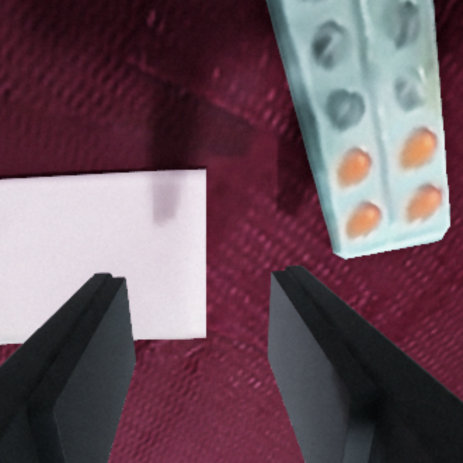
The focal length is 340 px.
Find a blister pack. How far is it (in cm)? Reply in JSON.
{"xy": [350, 3], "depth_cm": 8.8}
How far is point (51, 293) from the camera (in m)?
0.118
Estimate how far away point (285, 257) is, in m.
0.116
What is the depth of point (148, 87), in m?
0.097
